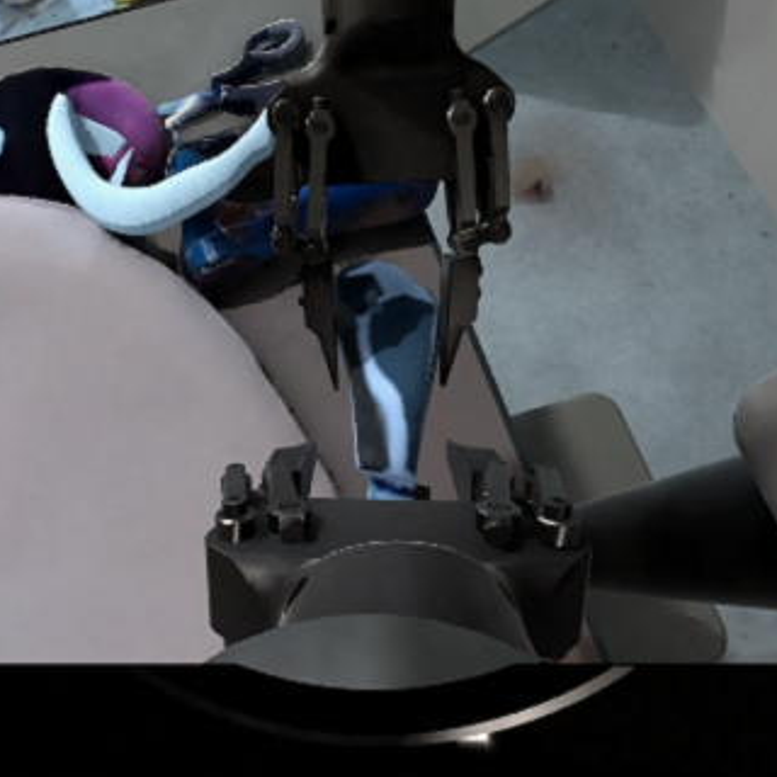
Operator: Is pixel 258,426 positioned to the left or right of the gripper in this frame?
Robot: left
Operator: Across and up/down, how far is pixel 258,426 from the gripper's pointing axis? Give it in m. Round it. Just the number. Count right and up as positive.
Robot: [-0.08, -0.02]
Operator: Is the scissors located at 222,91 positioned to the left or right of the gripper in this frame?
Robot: left
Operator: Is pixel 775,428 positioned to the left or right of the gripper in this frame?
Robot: right
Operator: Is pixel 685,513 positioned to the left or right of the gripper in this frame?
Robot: right
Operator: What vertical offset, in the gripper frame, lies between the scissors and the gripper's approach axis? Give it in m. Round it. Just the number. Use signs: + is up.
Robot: 0.24
